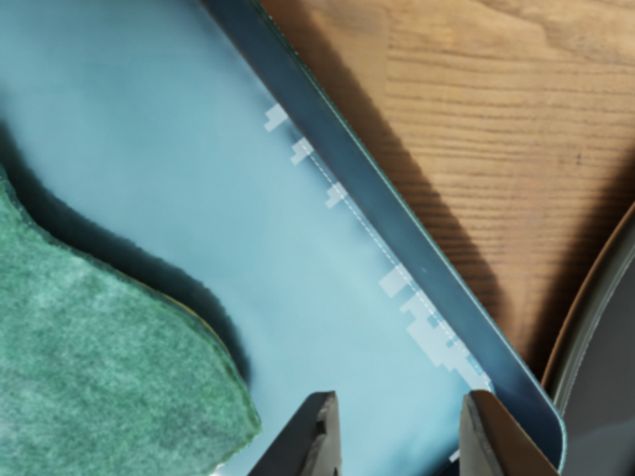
Where is the spot at column 497, row 371 left-right relative to the gripper fingers, and how far, in cm? Format: JSON Use signs: + is right.
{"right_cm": 3.4}
does the gripper's pointing line pass within 4 cm of the spot at column 576, row 186
Format: JSON
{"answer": false}
The spot at column 576, row 186: how far in front of the fingers, along the direction the hand points, in cm? Format: JSON
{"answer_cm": 14.3}
How far to go forward till I'm level with the spot at column 497, row 371, in cm? Format: JSON
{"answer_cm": 9.1}
